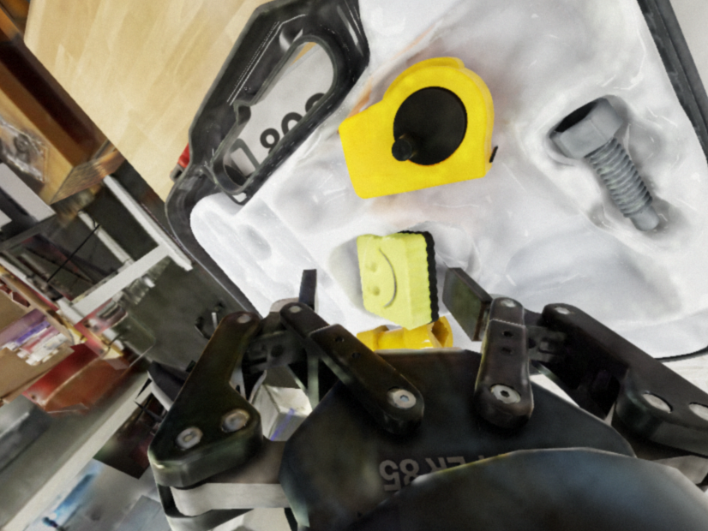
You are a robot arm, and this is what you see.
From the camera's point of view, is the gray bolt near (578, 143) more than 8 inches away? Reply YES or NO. NO
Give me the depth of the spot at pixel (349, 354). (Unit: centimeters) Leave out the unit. 8.9
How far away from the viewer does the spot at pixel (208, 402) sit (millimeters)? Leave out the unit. 77
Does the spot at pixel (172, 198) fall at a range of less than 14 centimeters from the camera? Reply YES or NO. NO
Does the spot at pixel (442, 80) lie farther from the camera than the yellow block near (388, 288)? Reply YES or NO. NO
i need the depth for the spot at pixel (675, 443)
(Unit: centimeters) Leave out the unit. 8.0
